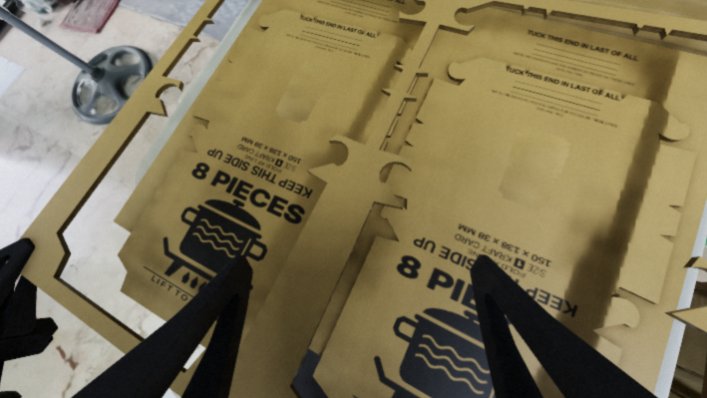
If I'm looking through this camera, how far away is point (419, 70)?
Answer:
22.1 centimetres
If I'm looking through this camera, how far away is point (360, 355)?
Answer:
21.1 centimetres
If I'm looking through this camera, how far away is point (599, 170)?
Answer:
21.9 centimetres
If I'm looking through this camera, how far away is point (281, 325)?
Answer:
17.0 centimetres
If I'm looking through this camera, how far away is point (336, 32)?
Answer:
30.8 centimetres
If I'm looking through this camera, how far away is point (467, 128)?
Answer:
24.9 centimetres
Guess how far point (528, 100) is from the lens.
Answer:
24.7 centimetres
